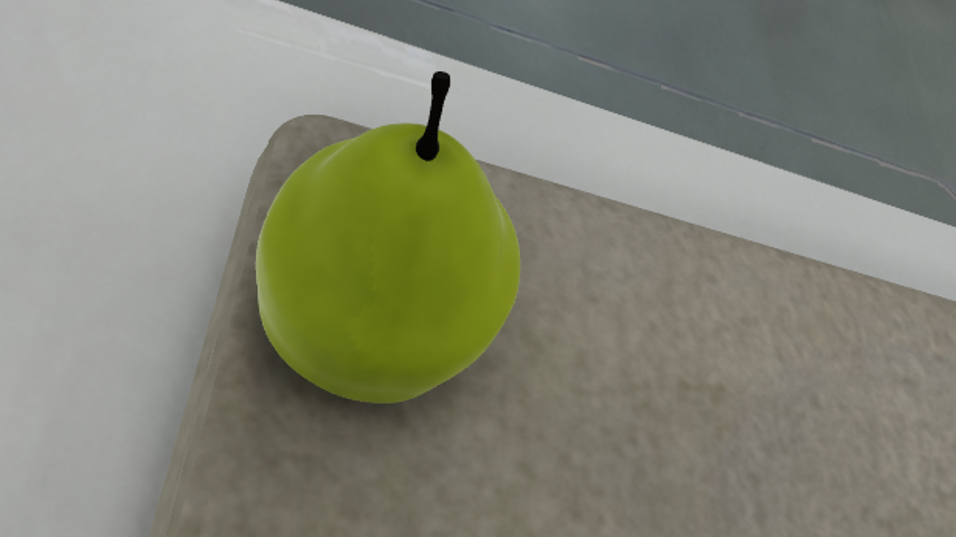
the green pear breadth - 69mm
the green pear distance to camera - 182mm
